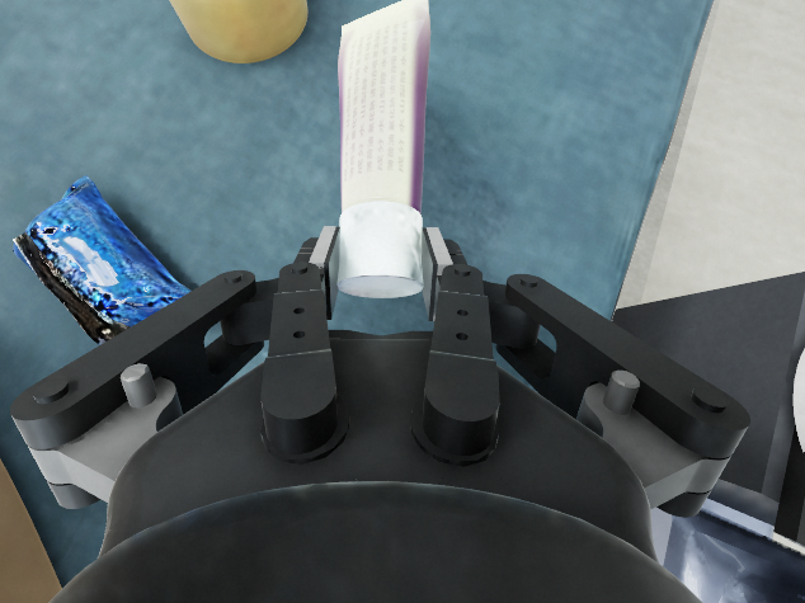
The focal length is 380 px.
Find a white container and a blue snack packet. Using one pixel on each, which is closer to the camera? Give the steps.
White container: pixel (382, 67), depth ≈ 17.2 cm
Blue snack packet: pixel (111, 279), depth ≈ 19.6 cm
Comparison: 17.2 < 19.6
Closer: white container
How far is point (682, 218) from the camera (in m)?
1.050
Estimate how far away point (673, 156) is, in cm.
110.1
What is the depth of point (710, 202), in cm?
106.4
